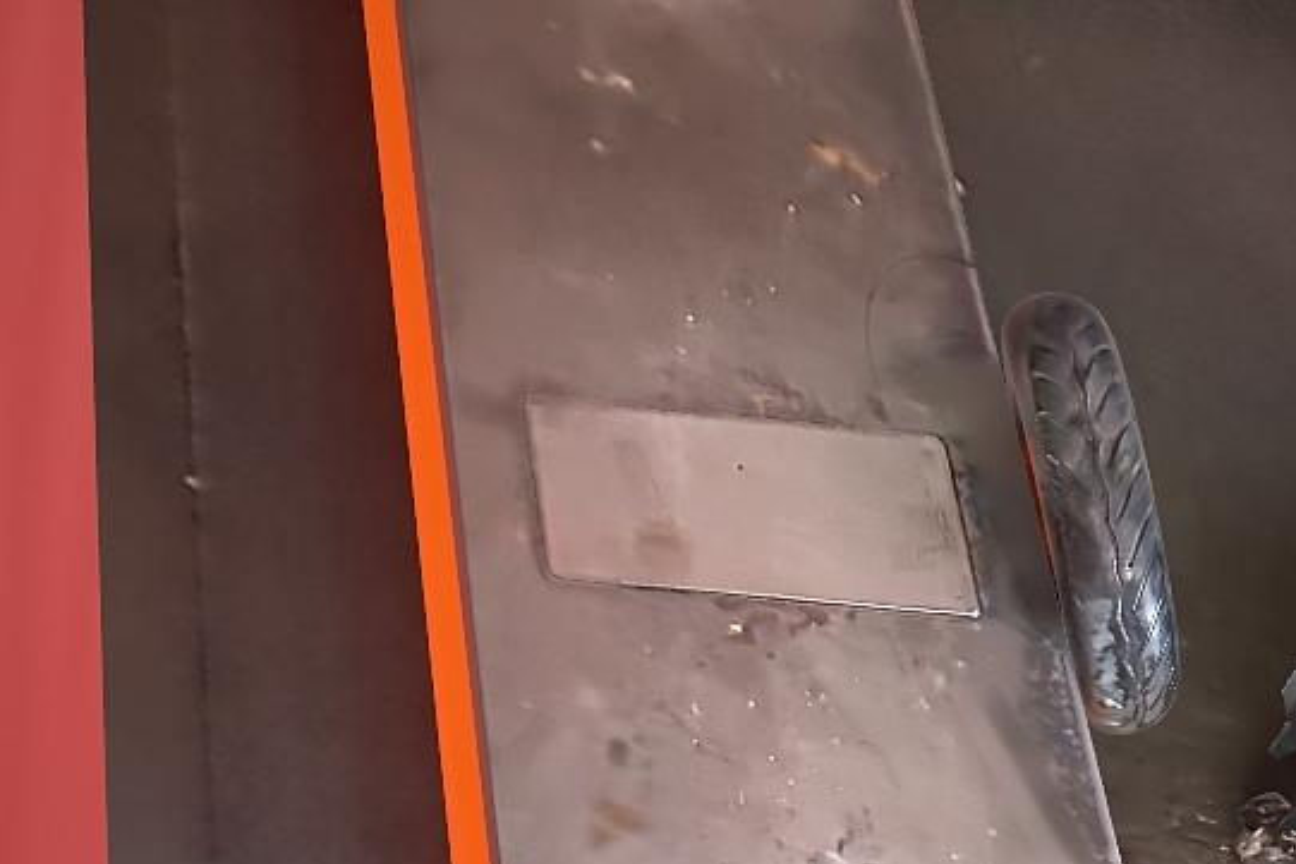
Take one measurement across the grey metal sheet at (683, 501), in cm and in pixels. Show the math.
Physical size: about 39.0 cm
Endpoints: (534, 485), (957, 531)
Size in pixels = sqrt((957 - 534)^2 + (531 - 485)^2) = 425 px
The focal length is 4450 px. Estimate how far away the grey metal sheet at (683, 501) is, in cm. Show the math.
Distance from the camera = focal length * physical size / size in pixels = 4450 * 39.0 / 425 = 408.4 cm
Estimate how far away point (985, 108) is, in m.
4.804
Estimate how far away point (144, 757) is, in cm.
380.3
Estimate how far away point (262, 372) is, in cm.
419.3
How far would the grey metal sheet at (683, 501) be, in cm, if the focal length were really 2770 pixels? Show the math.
Distance from the camera = focal length * physical size / size in pixels = 2770 * 39.0 / 425 = 254.2 cm
